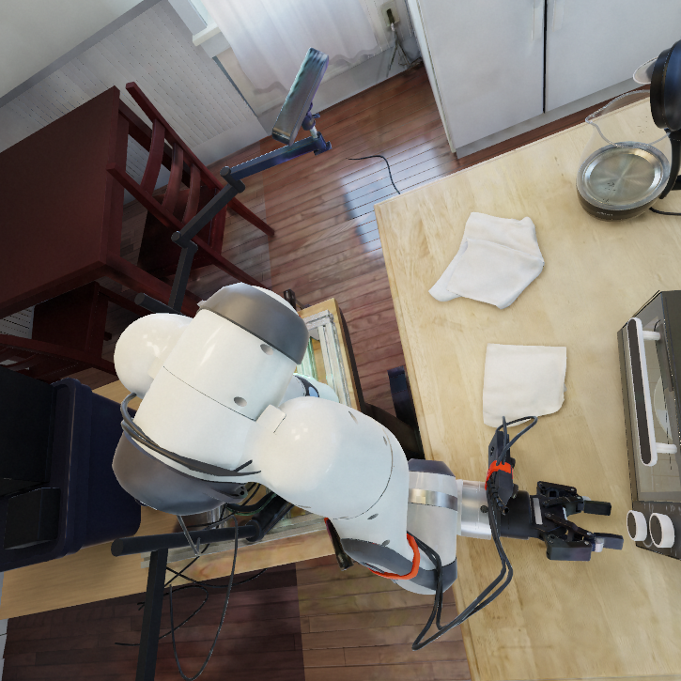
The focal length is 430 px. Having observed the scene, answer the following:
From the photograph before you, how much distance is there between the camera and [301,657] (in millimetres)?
1685

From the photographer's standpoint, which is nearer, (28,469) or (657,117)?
(657,117)

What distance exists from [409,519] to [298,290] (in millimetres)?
1764

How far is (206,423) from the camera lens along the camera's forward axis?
353mm

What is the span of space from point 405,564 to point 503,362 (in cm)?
49.1

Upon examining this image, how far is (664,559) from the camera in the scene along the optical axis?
26.32 inches

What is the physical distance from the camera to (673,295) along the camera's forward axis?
1.969 feet

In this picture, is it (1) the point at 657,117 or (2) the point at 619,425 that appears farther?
(2) the point at 619,425

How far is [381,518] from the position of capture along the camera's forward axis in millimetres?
439

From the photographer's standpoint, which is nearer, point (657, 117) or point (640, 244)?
point (657, 117)

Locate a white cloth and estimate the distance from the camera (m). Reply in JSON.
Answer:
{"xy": [490, 269], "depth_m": 0.921}

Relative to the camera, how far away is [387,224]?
107.7cm

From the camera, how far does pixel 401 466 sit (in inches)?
17.61

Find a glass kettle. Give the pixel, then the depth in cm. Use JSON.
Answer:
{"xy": [620, 167], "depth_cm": 73.5}

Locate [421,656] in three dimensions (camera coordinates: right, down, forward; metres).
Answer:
(0.290, 1.132, 1.529)

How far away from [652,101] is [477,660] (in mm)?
918

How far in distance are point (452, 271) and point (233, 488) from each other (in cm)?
73.6

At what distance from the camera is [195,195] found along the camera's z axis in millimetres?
1890

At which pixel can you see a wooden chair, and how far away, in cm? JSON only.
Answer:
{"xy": [160, 217], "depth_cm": 170.8}

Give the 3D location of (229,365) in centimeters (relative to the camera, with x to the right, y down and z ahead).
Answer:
(-9.2, 2.1, 36.0)

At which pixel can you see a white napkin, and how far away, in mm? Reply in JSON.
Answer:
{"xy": [537, 392], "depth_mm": 807}
